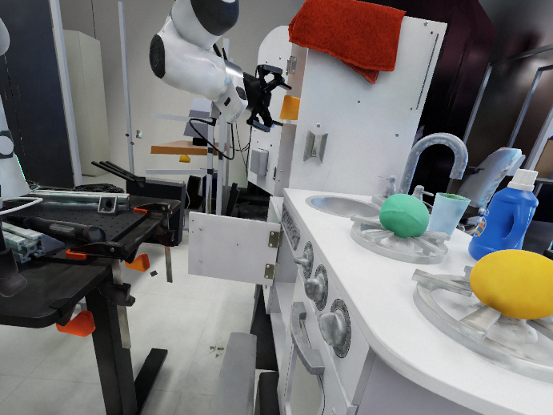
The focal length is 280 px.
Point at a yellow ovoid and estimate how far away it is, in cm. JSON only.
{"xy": [543, 289], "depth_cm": 20.4}
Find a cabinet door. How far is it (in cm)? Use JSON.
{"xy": [254, 244], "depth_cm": 72.7}
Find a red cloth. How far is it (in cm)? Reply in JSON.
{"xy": [372, 24], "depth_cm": 54.9}
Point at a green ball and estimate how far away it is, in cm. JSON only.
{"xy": [406, 220], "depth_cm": 36.2}
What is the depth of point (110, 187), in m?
0.87
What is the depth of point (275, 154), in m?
0.93
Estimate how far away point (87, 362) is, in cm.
116.9
